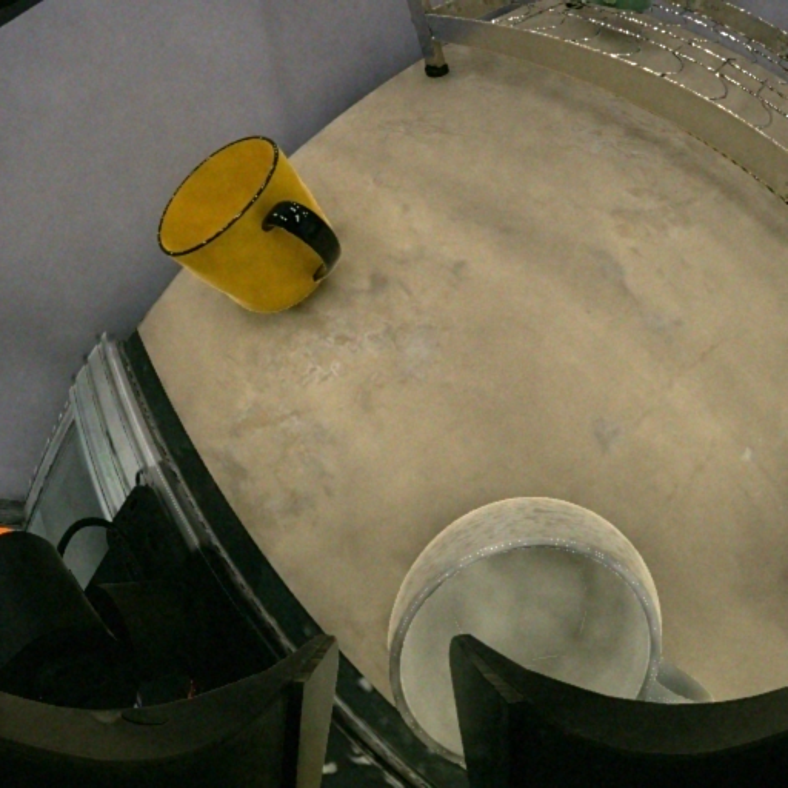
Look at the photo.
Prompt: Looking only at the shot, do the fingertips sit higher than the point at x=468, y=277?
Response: No

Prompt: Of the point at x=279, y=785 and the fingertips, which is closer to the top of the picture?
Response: The fingertips

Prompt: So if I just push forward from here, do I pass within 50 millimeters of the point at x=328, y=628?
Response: No

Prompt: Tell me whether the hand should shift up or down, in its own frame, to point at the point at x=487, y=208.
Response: Up

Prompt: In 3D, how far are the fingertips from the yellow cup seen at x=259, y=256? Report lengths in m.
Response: 0.184 meters

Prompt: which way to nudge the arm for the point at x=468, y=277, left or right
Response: Right

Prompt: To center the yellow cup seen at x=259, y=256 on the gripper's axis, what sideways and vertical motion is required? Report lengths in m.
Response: 0.072 meters left; 0.096 meters up

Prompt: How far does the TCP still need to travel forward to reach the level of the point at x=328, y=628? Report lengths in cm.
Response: 6.4 centimeters

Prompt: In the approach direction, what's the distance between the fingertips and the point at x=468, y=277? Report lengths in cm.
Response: 15.9 centimeters

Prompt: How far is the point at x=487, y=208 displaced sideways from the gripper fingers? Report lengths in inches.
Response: 2.3 inches right

